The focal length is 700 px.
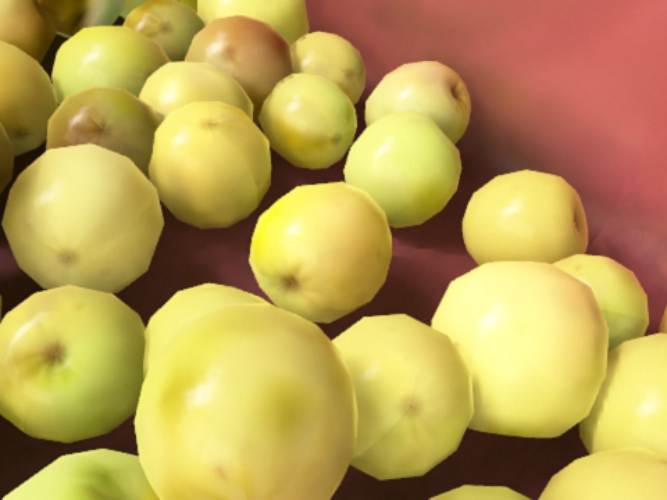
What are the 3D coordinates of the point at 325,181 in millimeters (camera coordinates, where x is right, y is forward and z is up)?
(-2, 217, 21)

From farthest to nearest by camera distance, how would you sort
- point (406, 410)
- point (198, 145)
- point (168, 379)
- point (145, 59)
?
point (145, 59) → point (198, 145) → point (406, 410) → point (168, 379)

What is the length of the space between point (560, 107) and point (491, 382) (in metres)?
0.10

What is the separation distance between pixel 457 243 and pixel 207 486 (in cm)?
12.5

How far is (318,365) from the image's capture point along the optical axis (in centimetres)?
10.6

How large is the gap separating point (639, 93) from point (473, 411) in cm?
10.4

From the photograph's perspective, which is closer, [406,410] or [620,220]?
[406,410]

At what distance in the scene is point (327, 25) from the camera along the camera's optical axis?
25.0cm

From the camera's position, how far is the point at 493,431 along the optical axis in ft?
0.46

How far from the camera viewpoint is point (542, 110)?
0.21 metres

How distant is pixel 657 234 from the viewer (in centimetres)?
19.9

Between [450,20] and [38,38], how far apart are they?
0.12 m

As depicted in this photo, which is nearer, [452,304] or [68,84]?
[452,304]

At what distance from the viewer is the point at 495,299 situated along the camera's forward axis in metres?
0.14

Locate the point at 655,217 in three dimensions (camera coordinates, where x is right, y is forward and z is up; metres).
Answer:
(0.092, 0.197, 0.009)

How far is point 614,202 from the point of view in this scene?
20.5 centimetres

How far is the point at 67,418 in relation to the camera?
0.12 m
